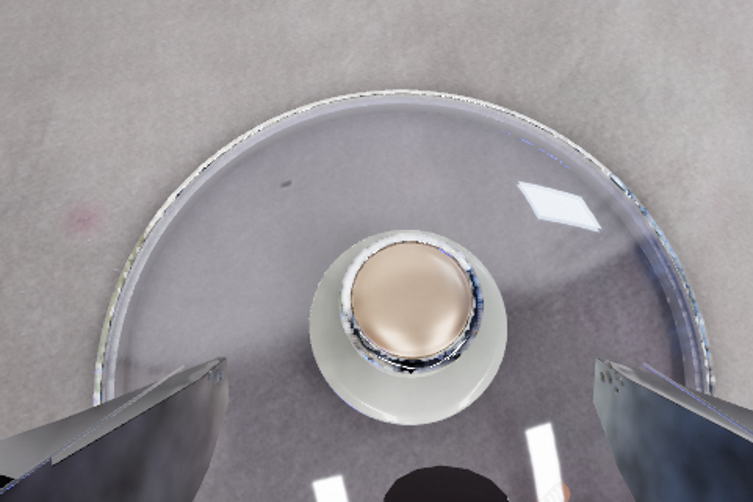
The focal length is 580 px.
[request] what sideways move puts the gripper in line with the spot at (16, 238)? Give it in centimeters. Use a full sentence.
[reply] With respect to the gripper tips, the lateral displacement of the spot at (16, 238) is 17.0 cm left.
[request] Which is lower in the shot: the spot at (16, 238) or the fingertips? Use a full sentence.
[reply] The fingertips are lower in the shot.
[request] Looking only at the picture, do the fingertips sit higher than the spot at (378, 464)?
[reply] Yes.
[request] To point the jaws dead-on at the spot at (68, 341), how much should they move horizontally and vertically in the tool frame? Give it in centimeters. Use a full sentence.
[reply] In the gripper's own frame, pointing the fingers straight at the spot at (68, 341) calls for a shift of 13.6 cm left and 4.0 cm down.
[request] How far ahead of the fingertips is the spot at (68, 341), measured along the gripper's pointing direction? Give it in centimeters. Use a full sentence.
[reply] The along-axis distance from the fingertips to the spot at (68, 341) works out to 10.9 cm.
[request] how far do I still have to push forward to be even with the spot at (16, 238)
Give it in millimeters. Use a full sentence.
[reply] For the fingertips to be even with the spot at (16, 238), the arm must advance 136 mm.
